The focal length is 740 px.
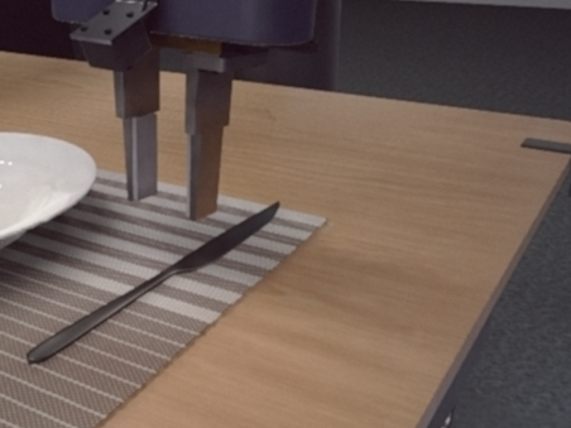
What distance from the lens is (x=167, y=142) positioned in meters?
0.66

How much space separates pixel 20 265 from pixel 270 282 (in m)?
0.16

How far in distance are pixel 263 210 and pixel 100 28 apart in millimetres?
205

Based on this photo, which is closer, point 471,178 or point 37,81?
point 471,178

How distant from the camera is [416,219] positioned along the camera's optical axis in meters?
0.52

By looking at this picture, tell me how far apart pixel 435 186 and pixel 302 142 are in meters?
0.14

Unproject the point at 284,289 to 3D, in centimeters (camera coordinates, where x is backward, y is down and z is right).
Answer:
(-43.0, 4.4, -0.1)

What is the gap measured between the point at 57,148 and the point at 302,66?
0.46 meters

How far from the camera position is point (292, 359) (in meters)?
0.37

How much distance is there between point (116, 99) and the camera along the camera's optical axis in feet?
1.32

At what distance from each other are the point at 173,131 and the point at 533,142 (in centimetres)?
31.2

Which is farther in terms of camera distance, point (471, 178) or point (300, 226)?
point (471, 178)

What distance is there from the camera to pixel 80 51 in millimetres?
2149

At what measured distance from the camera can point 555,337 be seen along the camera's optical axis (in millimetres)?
1492

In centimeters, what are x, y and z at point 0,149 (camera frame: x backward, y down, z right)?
(-55.2, -5.0, -21.8)

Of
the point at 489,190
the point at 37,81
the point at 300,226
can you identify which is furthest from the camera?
the point at 37,81

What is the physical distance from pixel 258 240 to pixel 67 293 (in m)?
0.13

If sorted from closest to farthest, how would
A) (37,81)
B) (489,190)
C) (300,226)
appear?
1. (300,226)
2. (489,190)
3. (37,81)

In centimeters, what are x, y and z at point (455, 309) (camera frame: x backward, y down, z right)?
(-41.3, 5.3, 9.1)

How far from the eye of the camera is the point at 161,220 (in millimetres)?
509

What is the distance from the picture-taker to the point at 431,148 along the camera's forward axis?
0.65 metres

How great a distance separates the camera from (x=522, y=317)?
1556 mm
